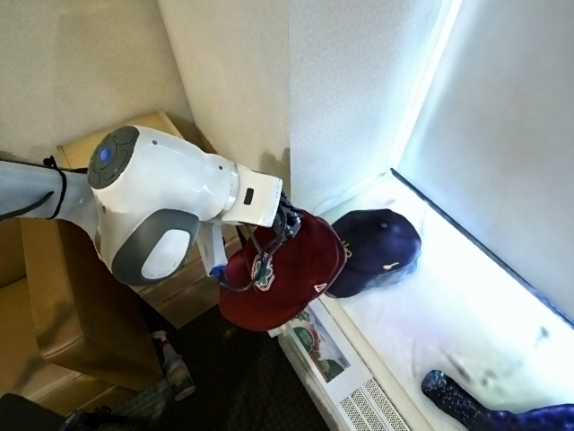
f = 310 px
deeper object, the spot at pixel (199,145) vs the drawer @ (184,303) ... The spot at pixel (199,145).
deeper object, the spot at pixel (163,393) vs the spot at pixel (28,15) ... The spot at pixel (163,393).
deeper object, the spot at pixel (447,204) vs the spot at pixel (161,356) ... The spot at pixel (161,356).
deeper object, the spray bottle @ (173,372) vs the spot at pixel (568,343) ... The spray bottle @ (173,372).
